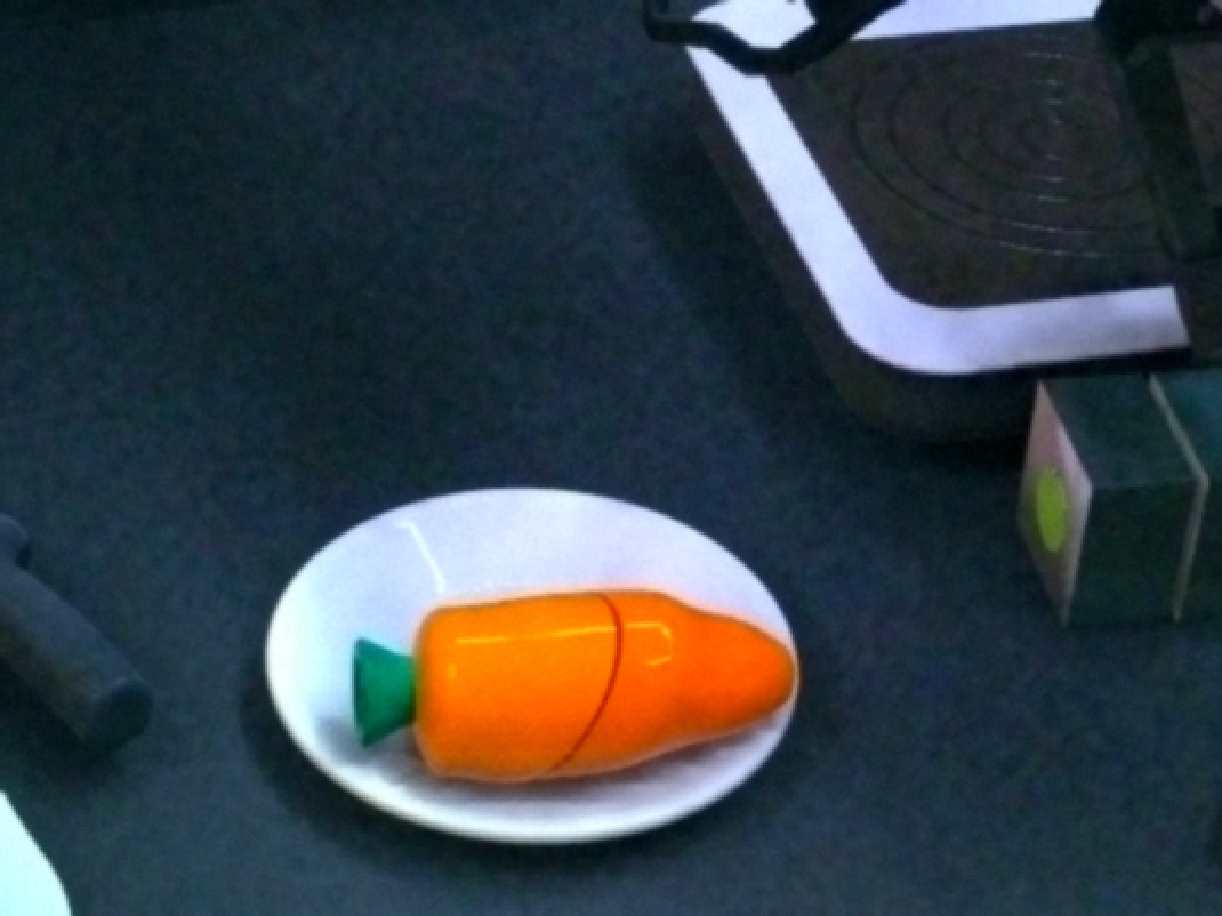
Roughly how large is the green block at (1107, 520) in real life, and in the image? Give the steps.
True size: about 5.0 cm
Edge pixels: (1098, 377), (1114, 625)
Size in pixels = sqrt((1114 - 1098)^2 + (625 - 377)^2) = 249 px
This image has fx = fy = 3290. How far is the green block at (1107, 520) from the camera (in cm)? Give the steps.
Distance from the camera = focal length * true size / size in pixels = 3290 * 5.0 / 249 = 66.1 cm
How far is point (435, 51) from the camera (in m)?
0.811
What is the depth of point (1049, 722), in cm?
63.7
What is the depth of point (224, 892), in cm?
58.4
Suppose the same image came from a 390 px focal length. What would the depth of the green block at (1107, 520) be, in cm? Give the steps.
Distance from the camera = focal length * true size / size in pixels = 390 * 5.0 / 249 = 7.8 cm
